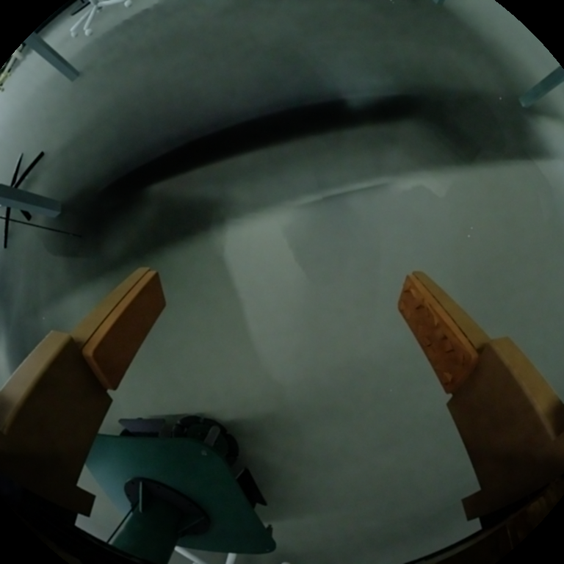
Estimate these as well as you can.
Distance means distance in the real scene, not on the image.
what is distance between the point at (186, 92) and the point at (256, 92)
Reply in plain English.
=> A string stretched from the point at (186, 92) to the point at (256, 92) would measure 25.5 cm.
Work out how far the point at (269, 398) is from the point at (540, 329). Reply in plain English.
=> The real-world distance between the point at (269, 398) and the point at (540, 329) is approximately 109.8 cm.
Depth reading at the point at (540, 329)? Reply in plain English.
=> The point at (540, 329) appears at a camera distance of 57.5 cm.
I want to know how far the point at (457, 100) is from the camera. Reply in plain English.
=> From where the picture was taken, the point at (457, 100) is about 57.3 cm away.
